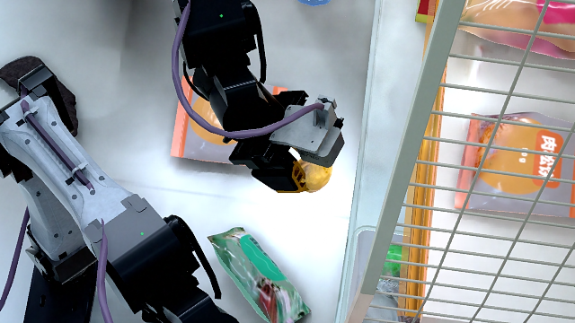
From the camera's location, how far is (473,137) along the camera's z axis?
195.1 cm

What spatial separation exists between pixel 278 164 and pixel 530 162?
0.297m

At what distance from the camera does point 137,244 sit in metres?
1.688

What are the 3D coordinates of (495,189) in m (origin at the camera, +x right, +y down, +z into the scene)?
(0.223, 0.030, 1.908)

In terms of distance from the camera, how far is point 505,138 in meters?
1.915

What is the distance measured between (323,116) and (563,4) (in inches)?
11.48

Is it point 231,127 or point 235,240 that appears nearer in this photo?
point 231,127

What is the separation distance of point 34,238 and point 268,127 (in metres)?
0.345

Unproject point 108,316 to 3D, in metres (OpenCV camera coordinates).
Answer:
(-0.165, 0.143, 1.645)

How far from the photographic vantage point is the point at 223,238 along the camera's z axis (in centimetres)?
233.0

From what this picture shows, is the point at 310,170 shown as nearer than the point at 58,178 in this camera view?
No

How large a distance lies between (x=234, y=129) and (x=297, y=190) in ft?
0.544

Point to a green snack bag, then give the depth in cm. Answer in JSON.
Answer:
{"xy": [268, 287], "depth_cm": 229.8}

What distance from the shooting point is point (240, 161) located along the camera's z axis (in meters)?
2.042

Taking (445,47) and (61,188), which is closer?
(445,47)

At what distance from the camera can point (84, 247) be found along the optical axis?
2.067 m

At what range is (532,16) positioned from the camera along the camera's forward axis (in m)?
1.953

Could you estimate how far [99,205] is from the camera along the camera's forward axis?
1717 mm
